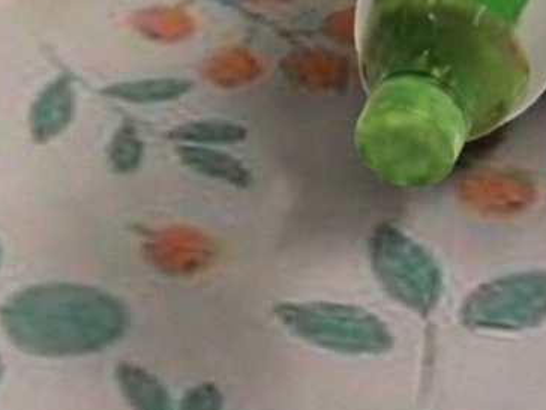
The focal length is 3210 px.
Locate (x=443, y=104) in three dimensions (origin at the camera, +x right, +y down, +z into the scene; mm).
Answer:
(48, -28, 910)

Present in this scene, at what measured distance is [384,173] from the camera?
36.32 inches

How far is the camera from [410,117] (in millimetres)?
907

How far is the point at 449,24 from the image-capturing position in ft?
3.03

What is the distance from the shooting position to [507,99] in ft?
3.06

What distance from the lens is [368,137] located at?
3.006ft

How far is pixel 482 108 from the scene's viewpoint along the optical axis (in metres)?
0.93

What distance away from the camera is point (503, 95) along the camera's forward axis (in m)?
0.93

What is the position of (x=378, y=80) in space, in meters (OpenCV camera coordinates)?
(0.031, -0.036, 0.935)

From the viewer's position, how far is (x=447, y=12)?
924 millimetres

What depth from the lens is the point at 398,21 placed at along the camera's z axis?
929mm
